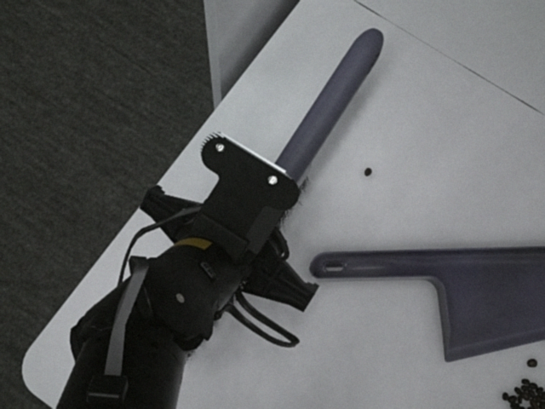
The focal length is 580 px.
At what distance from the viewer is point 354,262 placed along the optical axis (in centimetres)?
65.0

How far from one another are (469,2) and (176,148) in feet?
2.890

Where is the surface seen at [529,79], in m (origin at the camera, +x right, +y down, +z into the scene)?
(0.325, -0.158, 0.734)

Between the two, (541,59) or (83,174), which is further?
(83,174)

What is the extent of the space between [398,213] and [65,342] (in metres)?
0.395

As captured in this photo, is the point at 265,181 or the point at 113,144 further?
the point at 113,144

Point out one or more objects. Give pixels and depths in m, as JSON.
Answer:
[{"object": "purple grey dustpan", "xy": [484, 296], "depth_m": 0.647}, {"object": "purple grey brush", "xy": [329, 104], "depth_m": 0.545}]

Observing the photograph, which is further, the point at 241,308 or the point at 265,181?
the point at 241,308

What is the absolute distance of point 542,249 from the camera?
653 mm

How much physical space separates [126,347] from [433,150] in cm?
50.8

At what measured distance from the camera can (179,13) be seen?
1.583 meters

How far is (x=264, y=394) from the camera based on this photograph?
612mm

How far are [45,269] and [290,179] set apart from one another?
43.90 inches

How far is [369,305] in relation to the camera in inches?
25.35

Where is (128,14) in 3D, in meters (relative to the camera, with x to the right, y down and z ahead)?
(-0.392, -0.515, 1.573)

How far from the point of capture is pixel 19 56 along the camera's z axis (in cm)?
152.1

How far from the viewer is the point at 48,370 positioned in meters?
0.607

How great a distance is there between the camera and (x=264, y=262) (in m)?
0.476
